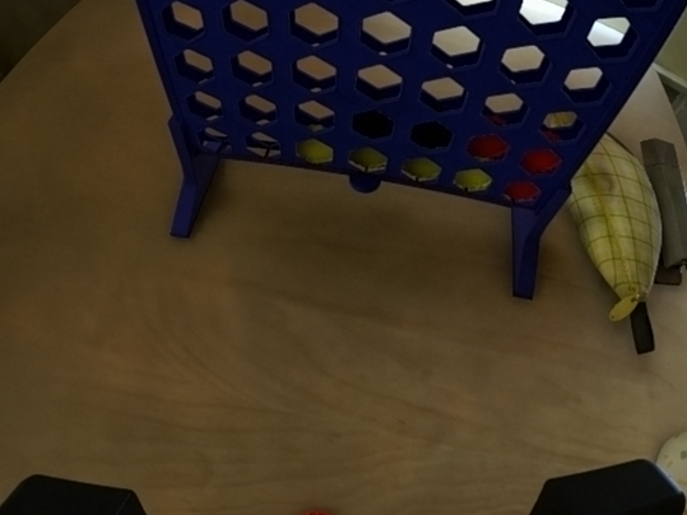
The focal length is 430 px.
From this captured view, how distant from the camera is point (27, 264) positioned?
0.291 m

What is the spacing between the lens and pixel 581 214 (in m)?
0.318

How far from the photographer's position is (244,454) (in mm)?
239

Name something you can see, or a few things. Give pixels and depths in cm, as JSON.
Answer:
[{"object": "blue gameboard", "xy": [625, 58], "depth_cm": 15.9}]

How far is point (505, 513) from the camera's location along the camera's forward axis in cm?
22.7

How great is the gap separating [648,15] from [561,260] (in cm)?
21.8

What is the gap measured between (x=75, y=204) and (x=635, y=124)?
60.6 centimetres

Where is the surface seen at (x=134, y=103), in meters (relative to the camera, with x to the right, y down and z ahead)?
(-0.211, -0.161, 0.380)

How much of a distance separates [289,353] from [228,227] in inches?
4.30

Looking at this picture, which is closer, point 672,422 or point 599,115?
point 599,115

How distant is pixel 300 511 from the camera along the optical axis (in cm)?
22.4

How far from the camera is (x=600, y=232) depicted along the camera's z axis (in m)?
0.299

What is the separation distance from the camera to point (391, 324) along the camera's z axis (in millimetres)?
285

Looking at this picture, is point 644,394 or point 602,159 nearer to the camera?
point 644,394

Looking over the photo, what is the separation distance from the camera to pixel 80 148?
1.153 ft

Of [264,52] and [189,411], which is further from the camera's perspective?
[189,411]

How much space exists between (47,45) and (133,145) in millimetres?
314

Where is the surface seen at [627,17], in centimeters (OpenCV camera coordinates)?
(12.5, -10.9, 13.9)
